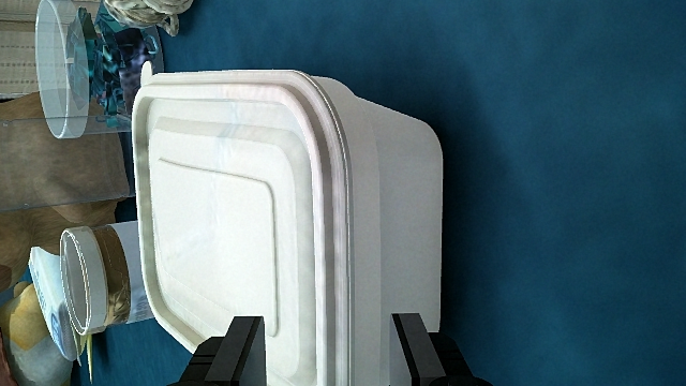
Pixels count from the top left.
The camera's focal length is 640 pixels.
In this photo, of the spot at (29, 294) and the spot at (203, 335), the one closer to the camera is the spot at (203, 335).
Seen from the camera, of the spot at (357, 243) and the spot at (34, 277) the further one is the spot at (34, 277).
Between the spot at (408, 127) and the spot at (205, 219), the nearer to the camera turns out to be the spot at (408, 127).
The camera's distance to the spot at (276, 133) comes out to 22.0cm.
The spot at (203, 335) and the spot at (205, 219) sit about 6.6cm from each other.
